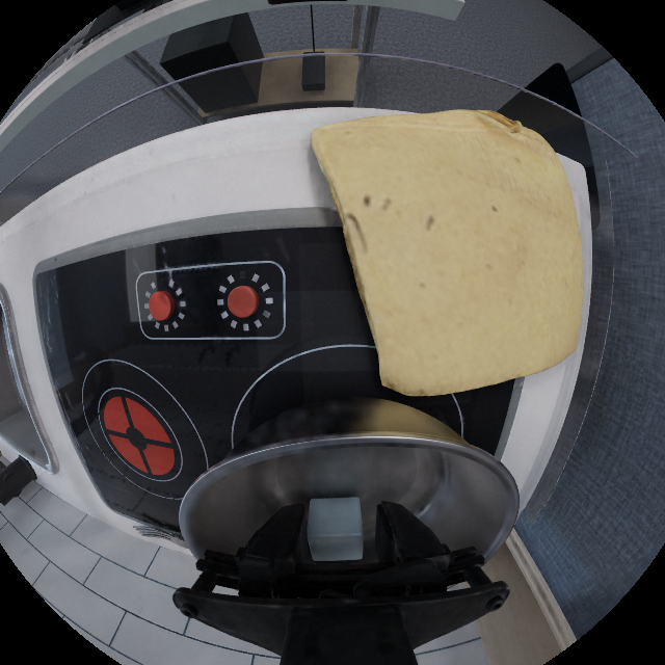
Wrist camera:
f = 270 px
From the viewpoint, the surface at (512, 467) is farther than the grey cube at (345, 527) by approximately 25 millimetres.
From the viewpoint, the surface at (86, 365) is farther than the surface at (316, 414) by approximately 30 millimetres.
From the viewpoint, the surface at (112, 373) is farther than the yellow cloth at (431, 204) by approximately 25 millimetres.
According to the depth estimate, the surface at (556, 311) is 85 millimetres from the camera.
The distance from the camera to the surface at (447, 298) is 86 millimetres.
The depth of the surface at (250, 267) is 93 millimetres.
